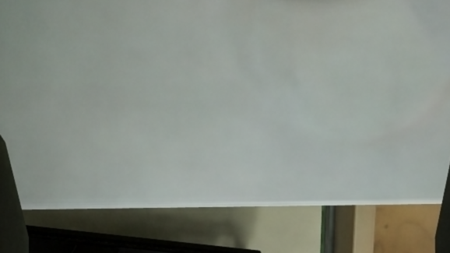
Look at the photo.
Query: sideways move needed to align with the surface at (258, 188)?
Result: right 6 millimeters
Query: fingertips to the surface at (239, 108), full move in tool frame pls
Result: left 2 millimeters / down 56 millimeters / forward 131 millimeters
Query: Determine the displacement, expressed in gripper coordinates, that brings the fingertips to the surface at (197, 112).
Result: left 18 millimeters / down 57 millimeters / forward 131 millimeters
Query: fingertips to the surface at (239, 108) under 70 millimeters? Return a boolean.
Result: false
